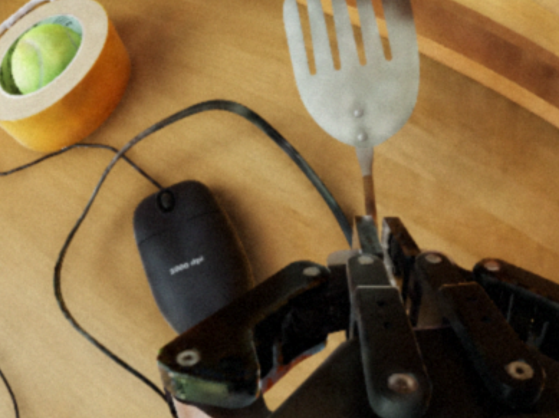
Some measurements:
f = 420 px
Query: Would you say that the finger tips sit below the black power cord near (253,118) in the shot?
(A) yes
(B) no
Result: A
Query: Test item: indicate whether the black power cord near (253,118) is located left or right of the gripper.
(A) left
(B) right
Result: A
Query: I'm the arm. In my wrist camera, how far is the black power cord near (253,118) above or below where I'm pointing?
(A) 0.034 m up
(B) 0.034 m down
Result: A
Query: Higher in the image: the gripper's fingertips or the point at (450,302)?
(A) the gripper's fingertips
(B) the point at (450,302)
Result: A
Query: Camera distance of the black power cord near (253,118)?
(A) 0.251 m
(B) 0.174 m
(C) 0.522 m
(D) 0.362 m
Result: A
